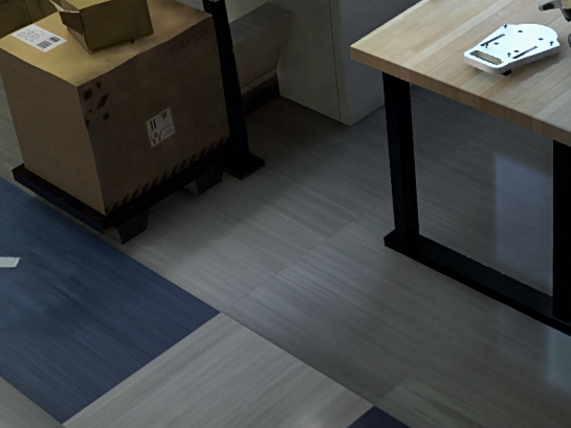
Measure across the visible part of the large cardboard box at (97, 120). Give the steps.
Real size ≈ 69.0 cm
Edge pixels: (15, 133), (224, 102)
Size in pixels = √((224 − 15)² + (133 − 102)²) = 211 px
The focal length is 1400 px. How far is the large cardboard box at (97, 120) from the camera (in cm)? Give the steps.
Depth = focal length × real size ÷ size in pixels = 1400 × 69.0 ÷ 211 = 457.8 cm
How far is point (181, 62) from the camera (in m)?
4.38
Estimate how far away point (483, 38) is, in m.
3.85
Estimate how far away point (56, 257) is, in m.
4.49
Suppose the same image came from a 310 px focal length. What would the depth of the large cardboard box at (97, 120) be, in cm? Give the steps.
Depth = focal length × real size ÷ size in pixels = 310 × 69.0 ÷ 211 = 101.4 cm
